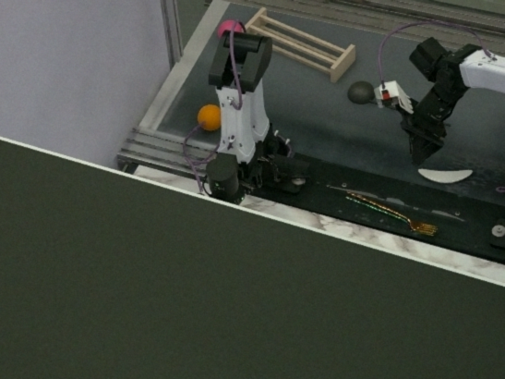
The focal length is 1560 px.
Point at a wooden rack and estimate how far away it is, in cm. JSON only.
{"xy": [340, 62], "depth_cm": 342.3}
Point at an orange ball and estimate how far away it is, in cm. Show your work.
Pixel: (213, 124)
Edges: (209, 104), (209, 130)
Span in the image = 130 - 104 = 26 px
Real span ≈ 5.5 cm
Depth = focal length · real span / span in the image = 1560 · 5.5 / 26 = 330.0 cm
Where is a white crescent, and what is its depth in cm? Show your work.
Pixel: (450, 175)
Edges: (423, 175), (467, 176)
Span in the image = √((467 - 423)² + (176 - 175)²) = 44 px
Real span ≈ 8.8 cm
Depth = focal length · real span / span in the image = 1560 · 8.8 / 44 = 312.0 cm
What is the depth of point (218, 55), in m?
2.962
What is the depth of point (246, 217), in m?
2.033
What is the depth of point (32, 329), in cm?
249.5
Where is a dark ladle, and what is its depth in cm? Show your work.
Pixel: (367, 93)
Edges: (362, 80), (362, 104)
Span in the image = 104 - 80 = 24 px
Real span ≈ 5.4 cm
Depth = focal length · real span / span in the image = 1560 · 5.4 / 24 = 351.0 cm
